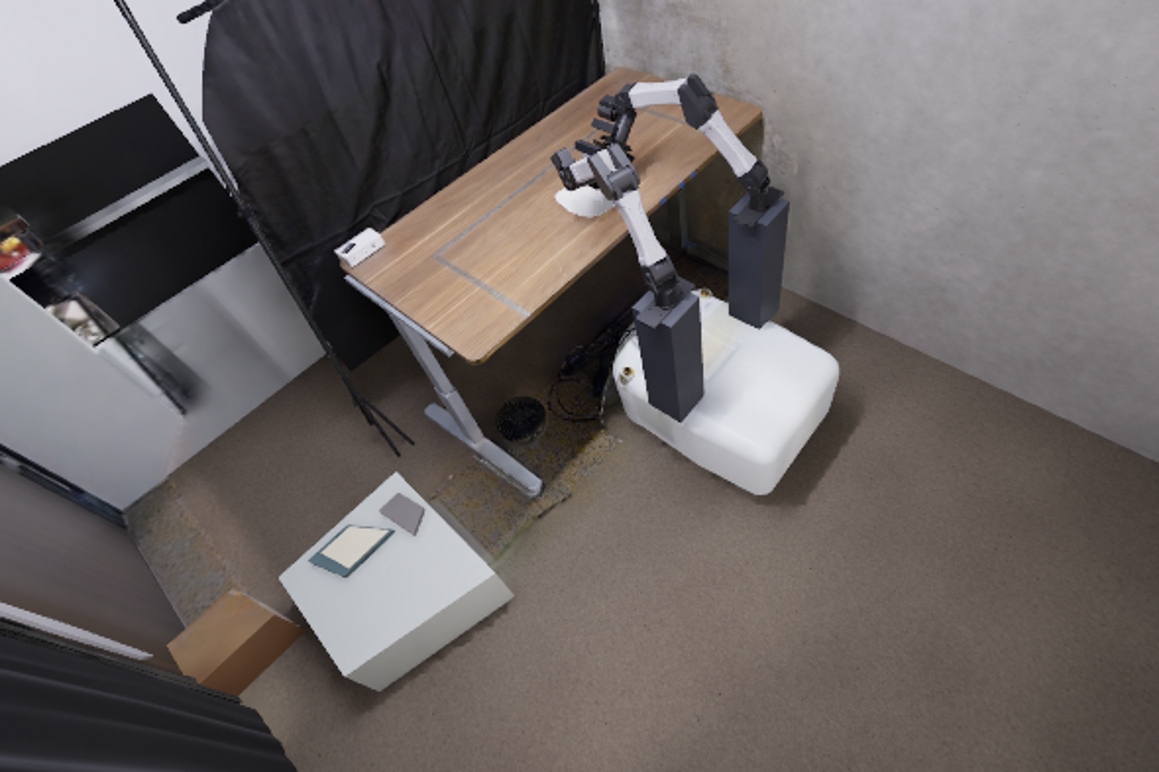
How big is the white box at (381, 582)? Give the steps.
Actual size ~ 55.4 cm
Opposite edges: (333, 528), (440, 648)
Apparent size = sqrt((440 - 333)**2 + (648 - 528)**2) = 161 px
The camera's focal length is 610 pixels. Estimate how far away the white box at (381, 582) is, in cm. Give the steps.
Depth = focal length * actual size / apparent size = 610 * 55.4 / 161 = 209.9 cm
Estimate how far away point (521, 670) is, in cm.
200.5
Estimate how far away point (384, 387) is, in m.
2.829
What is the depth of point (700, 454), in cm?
222.6
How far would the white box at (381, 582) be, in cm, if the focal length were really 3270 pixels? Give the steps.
Depth = focal length * actual size / apparent size = 3270 * 55.4 / 161 = 1125.2 cm
